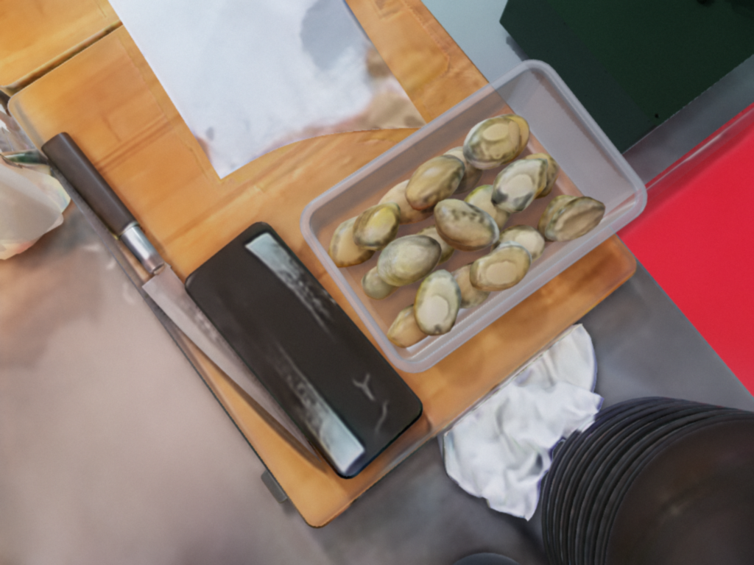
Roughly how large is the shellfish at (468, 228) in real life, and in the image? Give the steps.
True span ≈ 6.0 cm
Endpoints: (433, 211), (495, 242)
Span in the image = sqrt((495 - 433)^2 + (242 - 211)^2) = 69 px
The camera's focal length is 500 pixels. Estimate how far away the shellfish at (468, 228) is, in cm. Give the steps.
Distance from the camera = focal length * true span / span in the image = 500 * 6.0 / 69 = 43.5 cm
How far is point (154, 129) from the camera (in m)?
0.47
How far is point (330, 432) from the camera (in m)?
0.42
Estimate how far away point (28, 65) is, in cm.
48.0
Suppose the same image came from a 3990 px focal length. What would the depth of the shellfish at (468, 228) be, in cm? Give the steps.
Distance from the camera = focal length * true span / span in the image = 3990 * 6.0 / 69 = 347.0 cm
